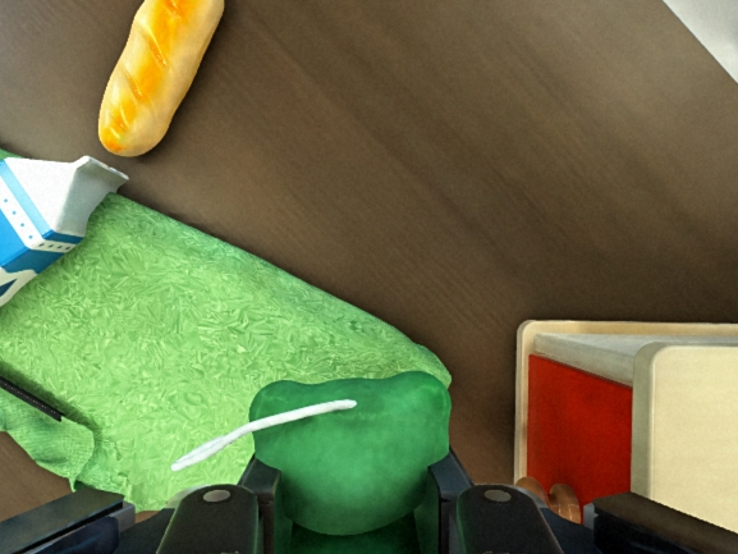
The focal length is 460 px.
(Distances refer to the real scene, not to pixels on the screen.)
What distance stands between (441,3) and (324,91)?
0.254 ft

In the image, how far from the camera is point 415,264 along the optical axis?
0.806 feet

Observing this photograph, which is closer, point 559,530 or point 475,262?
point 559,530

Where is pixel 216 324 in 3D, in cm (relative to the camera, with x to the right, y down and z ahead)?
(-7.4, 2.3, 21.9)

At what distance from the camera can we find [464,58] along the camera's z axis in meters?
0.25

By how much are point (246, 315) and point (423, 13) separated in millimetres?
182

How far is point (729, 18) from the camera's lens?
3.260 feet

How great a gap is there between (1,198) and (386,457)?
0.20 m

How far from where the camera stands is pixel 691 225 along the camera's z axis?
25.4 cm

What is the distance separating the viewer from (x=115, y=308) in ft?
0.72

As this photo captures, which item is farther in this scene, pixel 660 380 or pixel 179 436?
pixel 179 436

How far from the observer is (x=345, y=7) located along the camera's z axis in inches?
9.72

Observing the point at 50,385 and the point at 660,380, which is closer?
the point at 660,380

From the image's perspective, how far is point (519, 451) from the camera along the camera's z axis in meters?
0.24

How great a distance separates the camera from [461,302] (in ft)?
0.81

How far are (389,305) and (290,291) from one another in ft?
0.18

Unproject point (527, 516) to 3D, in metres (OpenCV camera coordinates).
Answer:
(0.022, 0.033, 0.064)
